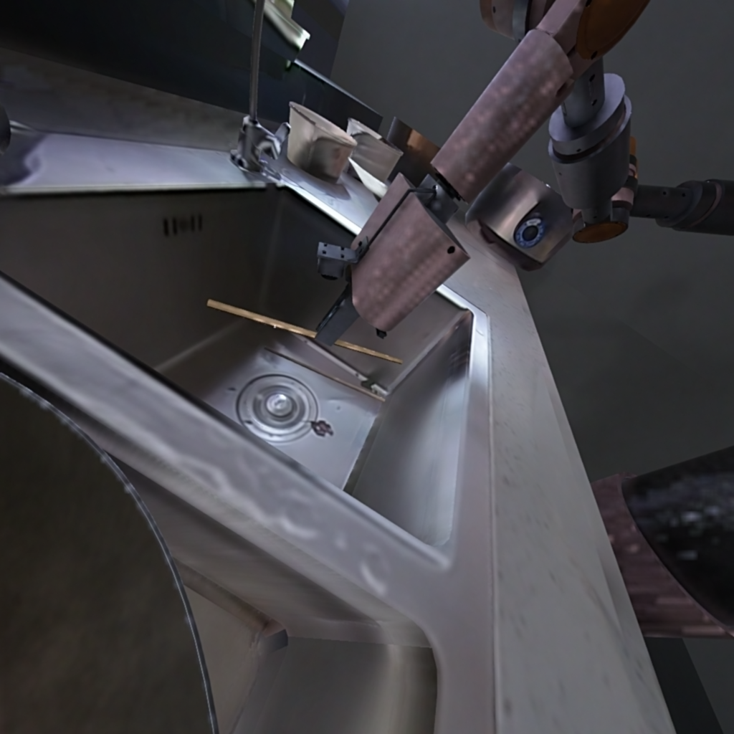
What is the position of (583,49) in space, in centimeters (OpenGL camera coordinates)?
(12.8, 18.7, -15.3)

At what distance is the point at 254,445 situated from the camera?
117 millimetres

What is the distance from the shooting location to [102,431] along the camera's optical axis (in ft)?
0.34

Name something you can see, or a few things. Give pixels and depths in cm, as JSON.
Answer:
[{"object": "metallic tap", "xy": [244, 150], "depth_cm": 31.5}, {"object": "strainer", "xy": [272, 406], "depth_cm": 35.9}, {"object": "cup", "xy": [310, 148], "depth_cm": 40.6}, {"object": "long wooden chopstick", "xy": [256, 318], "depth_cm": 28.0}]

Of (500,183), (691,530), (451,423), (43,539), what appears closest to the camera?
(43,539)

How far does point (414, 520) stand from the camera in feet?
0.55

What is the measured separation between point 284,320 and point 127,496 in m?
0.42

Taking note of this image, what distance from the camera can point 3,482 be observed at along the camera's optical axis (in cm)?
9.8

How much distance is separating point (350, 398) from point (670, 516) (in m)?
0.42

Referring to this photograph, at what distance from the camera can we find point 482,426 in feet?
0.66

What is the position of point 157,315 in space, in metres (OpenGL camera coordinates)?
(-0.232, 0.057, -0.287)

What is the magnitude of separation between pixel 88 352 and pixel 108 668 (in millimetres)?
114

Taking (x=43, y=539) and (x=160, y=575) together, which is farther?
(x=43, y=539)

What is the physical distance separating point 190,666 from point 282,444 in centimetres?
27.5

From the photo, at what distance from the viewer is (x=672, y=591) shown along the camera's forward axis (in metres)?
0.28

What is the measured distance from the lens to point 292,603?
0.524 feet

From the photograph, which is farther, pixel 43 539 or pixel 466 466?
pixel 466 466

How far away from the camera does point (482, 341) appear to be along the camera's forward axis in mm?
305
